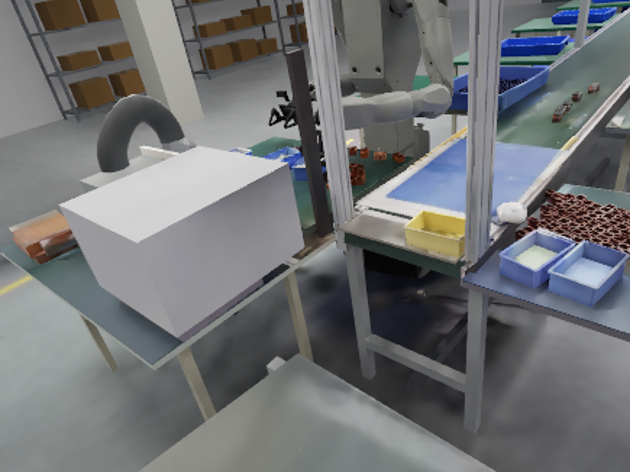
What depth would a depth sensor at the camera report for the yellow bin at (442, 232)?
A: 1.8 m
B: 2.7 m
C: 1.3 m
Answer:
C
Which is further into the scene, the orange-brown rectangular block at (39, 241) or the white box-shaped machine at (203, 207)?
A: the orange-brown rectangular block
B: the white box-shaped machine
Answer:
A
distance camera the spot at pixel (397, 20)
A: 0.4 m
B: 1.8 m
C: 0.7 m
D: 1.1 m
Answer:
B
what depth is the dark grey curved tube at (145, 109) at
A: 2.2 m
B: 1.3 m
Answer:
B
At what distance from the camera does the spot at pixel (32, 222) appear?
A: 1.7 m
B: 3.1 m
Answer:
A
